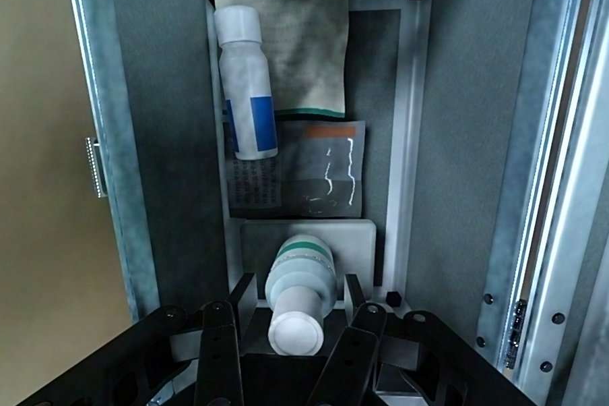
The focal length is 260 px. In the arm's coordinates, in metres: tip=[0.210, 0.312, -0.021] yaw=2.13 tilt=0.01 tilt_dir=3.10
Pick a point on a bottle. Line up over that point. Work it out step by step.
Bottle: at (244, 38)
Going straight down, the gripper lands at: (301, 282)
Error right in the image ≈ -0.030 m
Error up in the image ≈ 0.141 m
Image right, in the arm's axes = (cos(yaw), sin(yaw)) = (cos(2.13), sin(2.13)) = (-0.531, 0.848)
Image up, in the arm's axes = (-sin(yaw), cos(yaw)) = (-0.848, -0.531)
Move = error right × image right + error up × image up = -0.030 × (-0.531, 0.848) + 0.141 × (-0.848, -0.531) = (-0.104, -0.100) m
Target = tip + move = (0.210, 0.312) + (-0.104, -0.100) = (0.106, 0.212) m
Distance to move = √((-0.104)² + (-0.100)²) = 0.144 m
Lined up before the move (within 0.02 m)? 0.144 ≥ 0.02, so no
